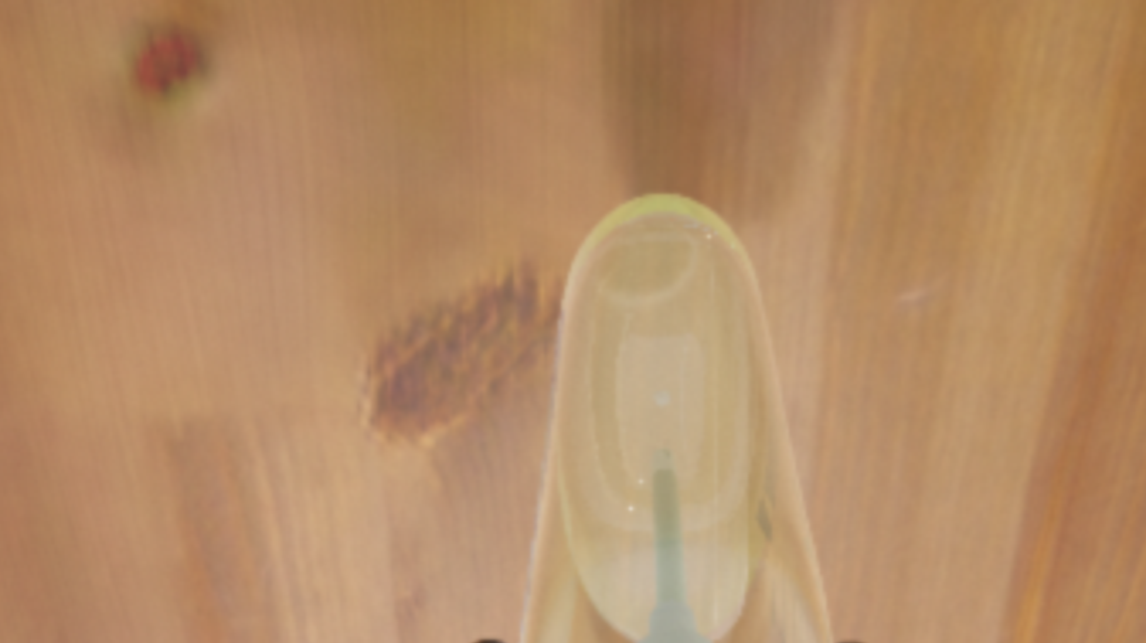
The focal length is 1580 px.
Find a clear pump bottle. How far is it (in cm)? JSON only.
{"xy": [698, 634], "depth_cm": 16.0}
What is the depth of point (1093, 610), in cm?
36.1
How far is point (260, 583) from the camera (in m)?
0.36
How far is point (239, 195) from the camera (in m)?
0.31
